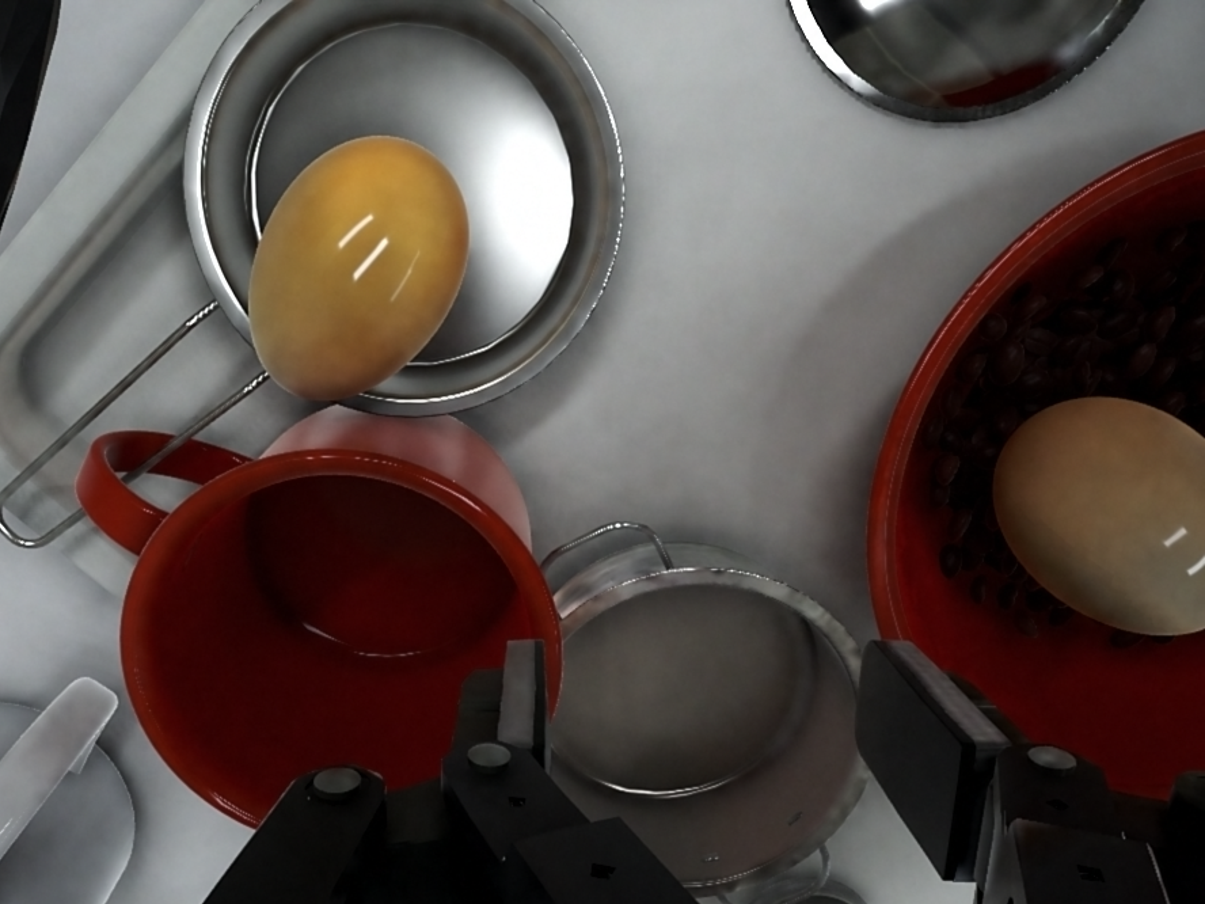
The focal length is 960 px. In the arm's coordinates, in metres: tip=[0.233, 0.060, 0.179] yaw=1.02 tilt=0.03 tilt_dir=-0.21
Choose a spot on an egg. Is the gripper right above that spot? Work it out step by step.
Egg: at (1129, 505)
Spot straight below the gripper: (624, 504)
Offset right in the picture: about 0.093 m
Offset up in the picture: about 0.022 m
Picture right, in the arm's axes = (cos(yaw), sin(yaw)) = (cos(1.02), sin(1.02)) = (0.523, 0.852)
Picture up, in the arm's axes = (-sin(yaw), cos(yaw)) = (-0.852, 0.523)
Move = offset right * picture right + offset up * picture up = 0.093 * (0.523, 0.852) + 0.022 * (-0.852, 0.523) = (0.030, 0.091) m
New position = tip + move = (0.233, 0.060) + (0.030, 0.091) = (0.263, 0.151) m
Length of the move = sqrt(0.030^2 + 0.091^2) = 0.096 m
Lined up (within 0.02 m)? 0.096 >= 0.02, so no
